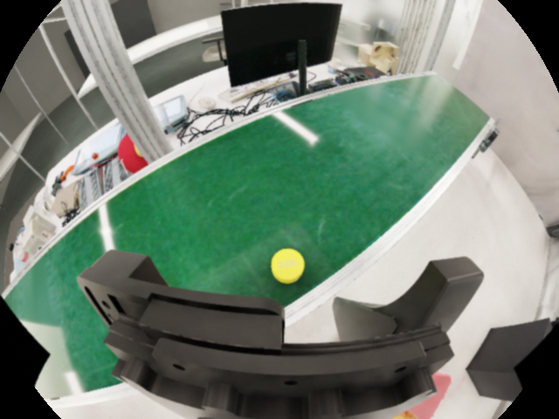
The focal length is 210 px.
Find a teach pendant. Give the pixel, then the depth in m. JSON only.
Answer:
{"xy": [82, 166], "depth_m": 0.557}

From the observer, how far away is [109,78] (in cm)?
19.0

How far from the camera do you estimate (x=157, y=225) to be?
0.23m

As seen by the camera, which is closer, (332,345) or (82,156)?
(332,345)

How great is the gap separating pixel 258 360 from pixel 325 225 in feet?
0.68

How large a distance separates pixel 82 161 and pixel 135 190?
0.70 meters

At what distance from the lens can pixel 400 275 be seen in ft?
1.26

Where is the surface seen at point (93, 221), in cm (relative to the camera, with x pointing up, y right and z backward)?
(-1.8, -29.1, -23.3)

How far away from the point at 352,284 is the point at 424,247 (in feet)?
0.69

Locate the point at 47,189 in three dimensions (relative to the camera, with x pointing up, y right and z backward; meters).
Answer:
(0.112, -1.317, -0.647)

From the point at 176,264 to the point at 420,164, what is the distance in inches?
14.47

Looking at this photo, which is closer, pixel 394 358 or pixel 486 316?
pixel 394 358

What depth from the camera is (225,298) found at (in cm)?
3.9

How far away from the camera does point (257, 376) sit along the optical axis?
0.99 inches

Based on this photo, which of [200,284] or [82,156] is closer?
[200,284]

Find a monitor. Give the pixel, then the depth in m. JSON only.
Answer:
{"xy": [259, 29], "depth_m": 0.507}

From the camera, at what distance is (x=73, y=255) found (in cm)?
20.5

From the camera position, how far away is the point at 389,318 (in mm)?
66

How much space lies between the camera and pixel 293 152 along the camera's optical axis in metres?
0.28
